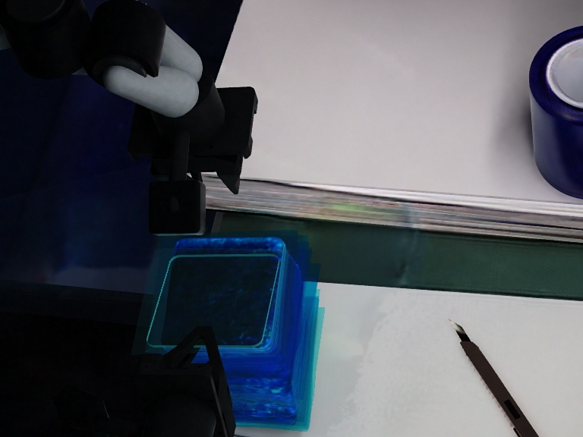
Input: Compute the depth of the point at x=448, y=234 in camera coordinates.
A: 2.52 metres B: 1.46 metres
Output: B
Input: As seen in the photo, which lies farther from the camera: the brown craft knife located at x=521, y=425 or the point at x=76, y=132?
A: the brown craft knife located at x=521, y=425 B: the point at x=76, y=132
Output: B
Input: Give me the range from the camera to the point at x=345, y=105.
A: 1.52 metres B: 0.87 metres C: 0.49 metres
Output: A
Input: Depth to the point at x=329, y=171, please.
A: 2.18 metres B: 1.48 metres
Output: B
